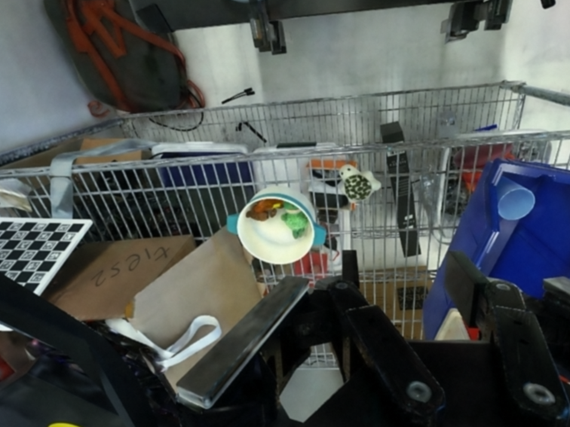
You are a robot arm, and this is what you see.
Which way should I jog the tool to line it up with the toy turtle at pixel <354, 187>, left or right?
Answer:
left
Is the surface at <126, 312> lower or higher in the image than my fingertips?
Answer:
lower
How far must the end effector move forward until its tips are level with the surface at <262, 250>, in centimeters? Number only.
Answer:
34.5
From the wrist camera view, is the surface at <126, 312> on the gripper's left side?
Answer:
yes
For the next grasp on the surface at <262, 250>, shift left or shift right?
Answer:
left
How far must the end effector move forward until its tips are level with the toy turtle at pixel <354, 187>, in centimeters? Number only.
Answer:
33.6
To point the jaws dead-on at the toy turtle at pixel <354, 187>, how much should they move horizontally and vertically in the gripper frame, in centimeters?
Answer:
1.5 left; 2.3 down
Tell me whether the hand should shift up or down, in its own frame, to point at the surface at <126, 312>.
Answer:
down
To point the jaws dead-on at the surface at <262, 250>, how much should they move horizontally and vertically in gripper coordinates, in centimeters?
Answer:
17.4 left; 13.7 down
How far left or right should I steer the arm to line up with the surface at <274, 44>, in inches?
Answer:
5.2 left
